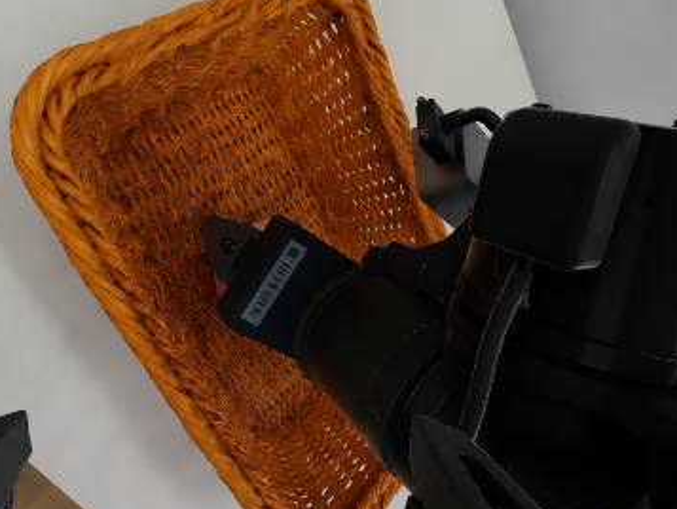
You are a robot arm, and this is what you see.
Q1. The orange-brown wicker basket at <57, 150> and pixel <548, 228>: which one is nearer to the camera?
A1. pixel <548, 228>

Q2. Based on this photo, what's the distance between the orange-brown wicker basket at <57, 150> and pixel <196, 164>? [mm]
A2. approximately 113 millimetres

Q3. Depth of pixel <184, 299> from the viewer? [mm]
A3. approximately 266 millimetres

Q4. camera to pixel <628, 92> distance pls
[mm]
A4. approximately 505 millimetres

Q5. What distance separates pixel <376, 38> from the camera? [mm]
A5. approximately 254 millimetres

